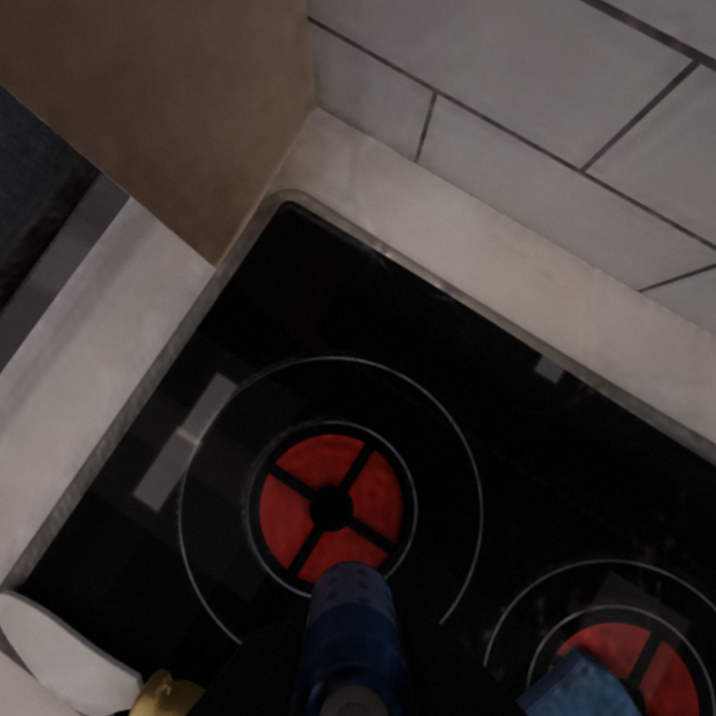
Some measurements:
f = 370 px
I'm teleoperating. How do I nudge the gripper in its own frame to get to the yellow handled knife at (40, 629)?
Shift 4.0in to the left, 0.6in down and 1.5in forward.
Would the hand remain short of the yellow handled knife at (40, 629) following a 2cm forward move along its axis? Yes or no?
Yes
